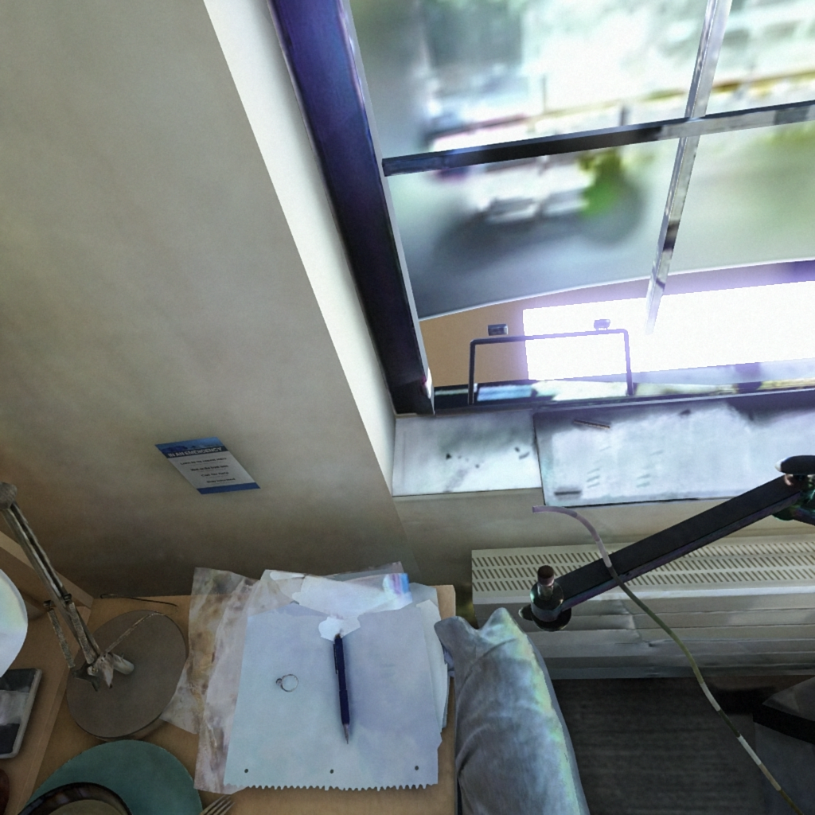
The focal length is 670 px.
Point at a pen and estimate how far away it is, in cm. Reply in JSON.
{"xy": [342, 678], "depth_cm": 88.5}
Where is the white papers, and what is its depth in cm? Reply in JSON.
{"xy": [411, 727], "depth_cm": 83.2}
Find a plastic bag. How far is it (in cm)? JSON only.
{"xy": [215, 665], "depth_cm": 92.8}
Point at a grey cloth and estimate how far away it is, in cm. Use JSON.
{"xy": [509, 764], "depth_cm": 67.9}
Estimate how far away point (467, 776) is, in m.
0.762
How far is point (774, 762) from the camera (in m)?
1.335
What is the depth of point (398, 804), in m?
0.814
